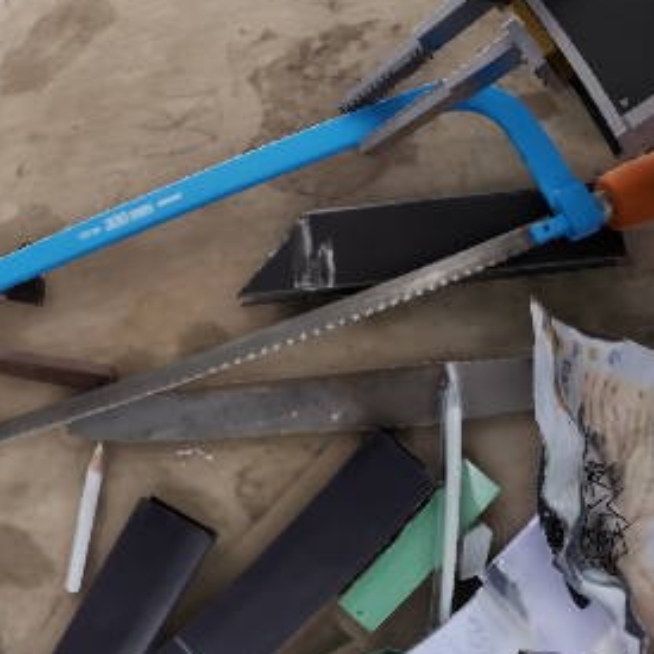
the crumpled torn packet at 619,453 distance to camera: 24.9 cm
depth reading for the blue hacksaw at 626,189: 25.7 cm
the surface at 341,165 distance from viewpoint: 31.7 cm
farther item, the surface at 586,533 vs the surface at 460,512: the surface at 460,512
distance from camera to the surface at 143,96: 33.8 cm
